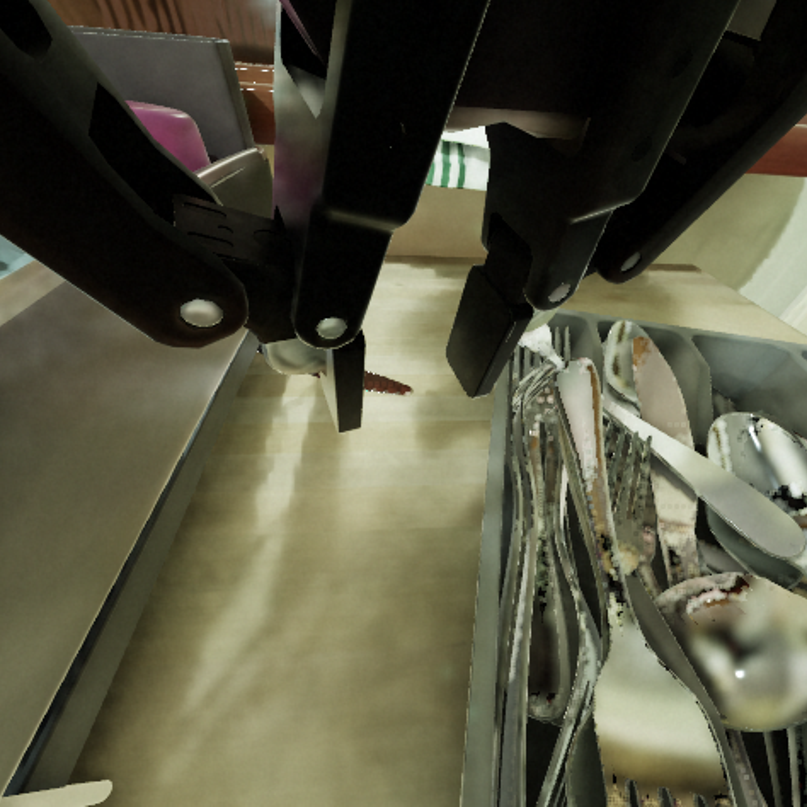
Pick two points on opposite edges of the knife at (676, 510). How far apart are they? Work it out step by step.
Physical size ≈ 4.9 cm
Edge pixels: (671, 470), (686, 580)
Size in pixels = √((686 - 671)² + (580 - 470)²) = 111 px
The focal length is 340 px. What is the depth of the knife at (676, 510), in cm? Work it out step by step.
Depth = focal length × physical size / size in pixels = 340 × 4.9 / 111 = 15.0 cm
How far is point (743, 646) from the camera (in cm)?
10.3
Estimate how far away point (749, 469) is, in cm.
15.9
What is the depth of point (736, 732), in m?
0.103
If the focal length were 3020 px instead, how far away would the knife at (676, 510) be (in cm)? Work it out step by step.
Depth = focal length × physical size / size in pixels = 3020 × 4.9 / 111 = 133.3 cm
